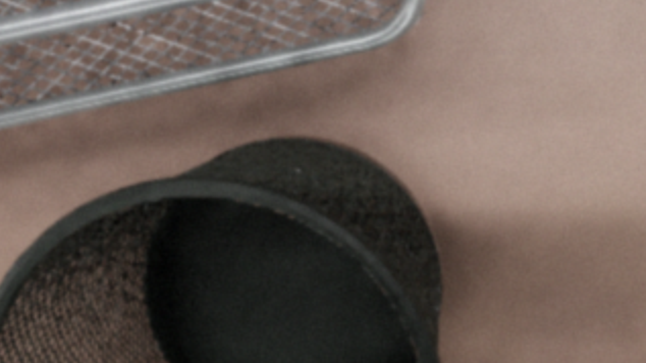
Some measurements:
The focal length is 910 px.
Question: Depth to the black mesh pen holder at pixel column 243, row 300, please. (Unit: cm) Return JSON.
Answer: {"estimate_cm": 27.0}

Question: Report the depth value at the point at column 186, row 253. (Unit: cm) Return JSON.
Answer: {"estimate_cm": 27.1}

Question: Next, the distance between the point at column 186, row 253 and the black mesh pen holder at pixel column 243, row 300. (Unit: cm) Return JSON.
Answer: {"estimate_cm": 2.1}

Question: How far away does the point at column 636, row 109 sit from the point where this was shot? (Unit: cm) Return JSON.
Answer: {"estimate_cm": 24.6}

Question: Give me the range from the camera to the point at column 45, row 204. (Unit: cm) Return JSON.
Answer: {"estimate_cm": 27.7}

Question: What distance is the point at column 343, row 300 from the camera at? (Unit: cm) Return JSON.
Answer: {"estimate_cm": 26.6}

